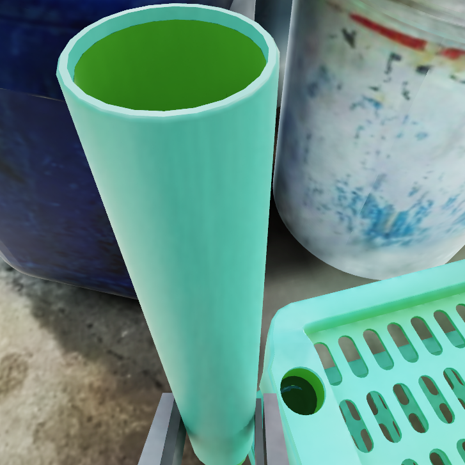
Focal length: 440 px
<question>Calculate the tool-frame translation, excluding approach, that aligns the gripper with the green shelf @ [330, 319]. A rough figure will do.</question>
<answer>6 cm to the right; 3 cm down.</answer>
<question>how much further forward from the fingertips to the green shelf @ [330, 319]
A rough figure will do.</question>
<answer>11 cm.</answer>
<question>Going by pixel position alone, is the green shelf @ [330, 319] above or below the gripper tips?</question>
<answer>Above.</answer>
